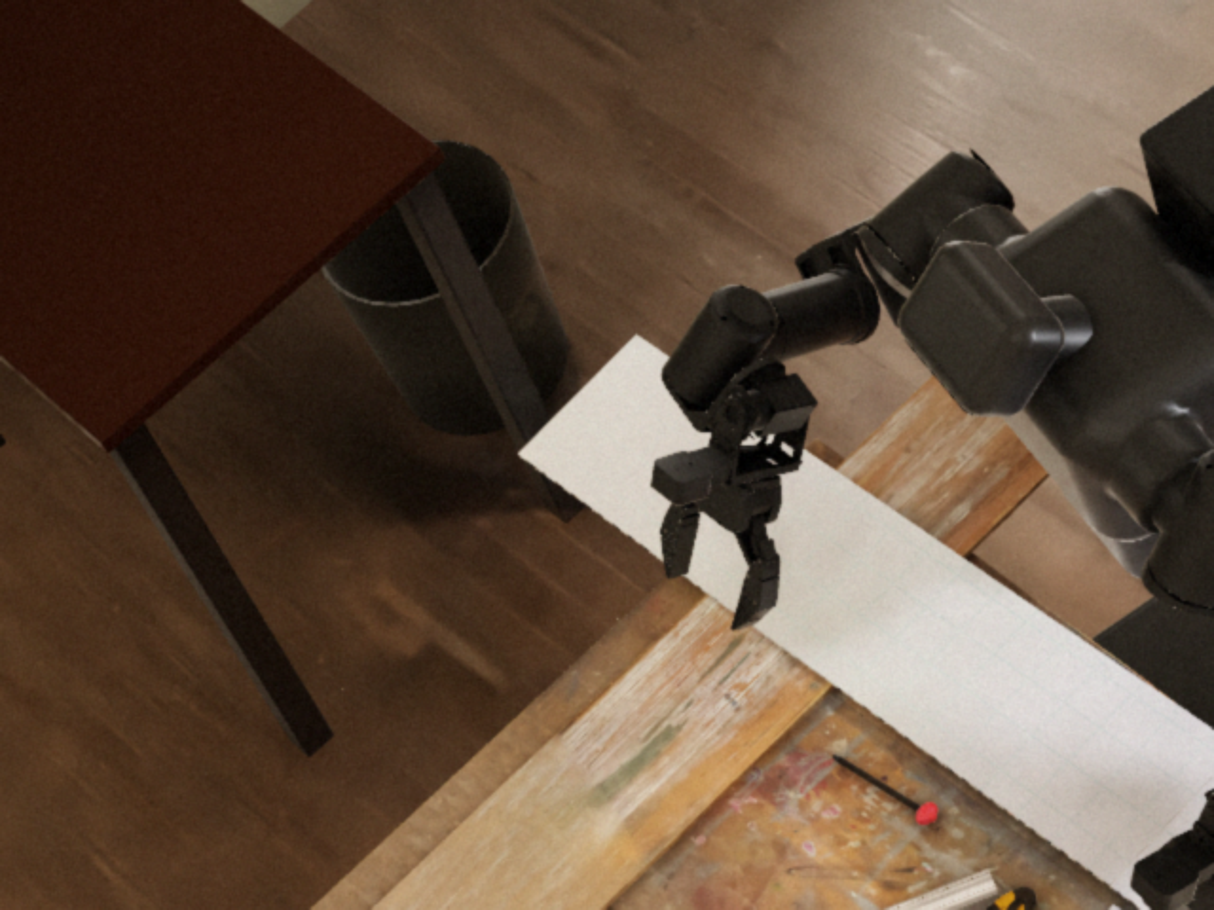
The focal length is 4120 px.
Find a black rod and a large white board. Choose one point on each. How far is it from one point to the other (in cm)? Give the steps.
Black rod: pixel (930, 816), depth ≈ 421.0 cm
Large white board: pixel (994, 655), depth ≈ 429.9 cm
Gap in the image plane ≈ 17.7 cm
Depth gap = 429.9 − 421.0 = 8.9 cm
Straight-line distance = √(gap in the image plane² + depth gap²) = √(17.7² + 8.9²) = 19.8 cm
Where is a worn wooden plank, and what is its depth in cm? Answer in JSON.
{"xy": [735, 691], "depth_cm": 436.7}
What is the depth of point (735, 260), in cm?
566.7
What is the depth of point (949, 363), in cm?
378.1
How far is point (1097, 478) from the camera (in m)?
3.822
